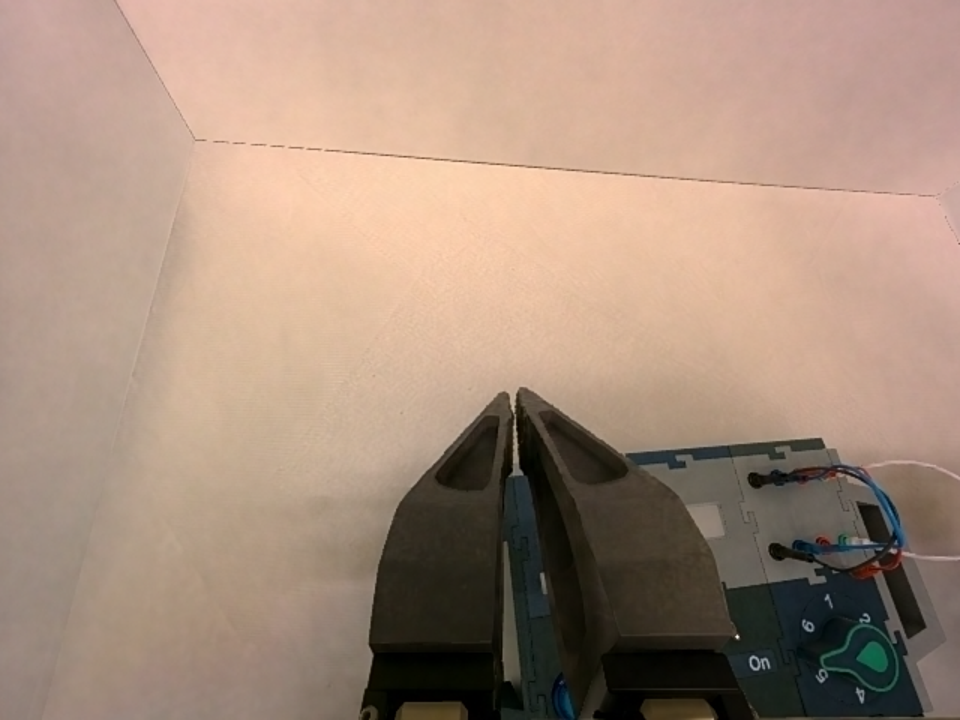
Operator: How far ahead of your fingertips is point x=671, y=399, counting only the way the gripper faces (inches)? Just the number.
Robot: 10.0
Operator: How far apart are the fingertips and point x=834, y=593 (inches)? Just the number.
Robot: 14.9
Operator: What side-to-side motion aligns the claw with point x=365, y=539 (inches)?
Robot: 4.7 to the left
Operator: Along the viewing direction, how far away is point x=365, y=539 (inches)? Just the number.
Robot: 14.3
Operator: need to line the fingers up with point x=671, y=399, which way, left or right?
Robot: right
